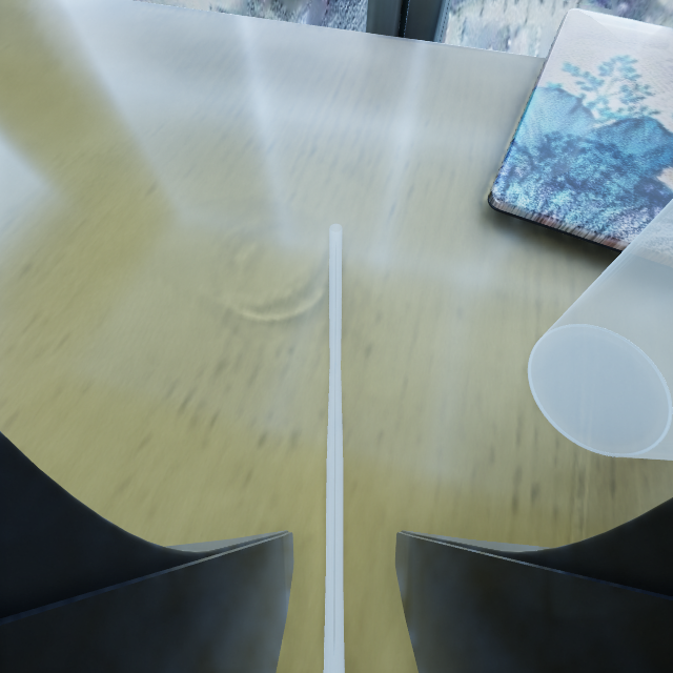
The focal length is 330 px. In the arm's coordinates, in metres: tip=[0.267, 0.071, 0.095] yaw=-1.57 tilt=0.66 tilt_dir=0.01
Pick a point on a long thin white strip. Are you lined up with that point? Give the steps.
Long thin white strip: pixel (335, 531)
Spot straight below the gripper: (343, 531)
Offset right in the picture ≈ -0.003 m
Offset up in the picture ≈ 0.000 m
Picture right, in the arm's axes = (cos(yaw), sin(yaw)) = (cos(-1.57), sin(-1.57)) = (0.001, -1.000)
Picture up, in the arm's axes = (-sin(yaw), cos(yaw)) = (1.000, 0.001)
Move = offset right × picture right + offset up × picture up = -0.003 × (0.001, -1.000) + 0.000 × (1.000, 0.001) = (0.000, 0.003) m
Goal = tip + move = (0.267, 0.071) + (0.000, 0.003) = (0.267, 0.074) m
Distance to move = √(0.000² + 0.003²) = 0.003 m
Lined up (within 0.02 m)? 0.003 < 0.02, so yes
